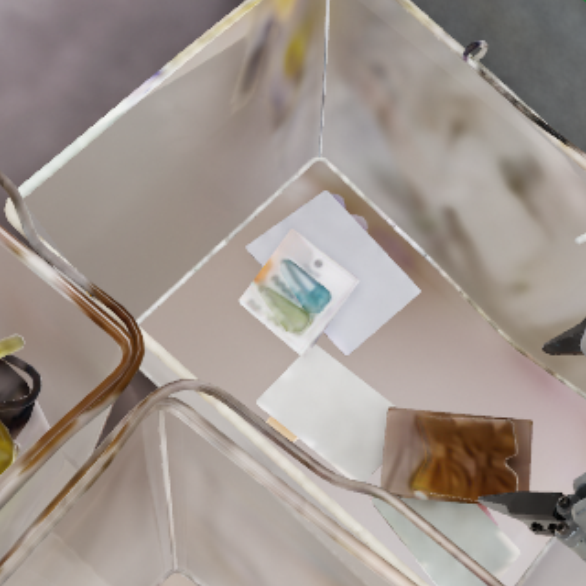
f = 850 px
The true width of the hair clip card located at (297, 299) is 2.4 inches.
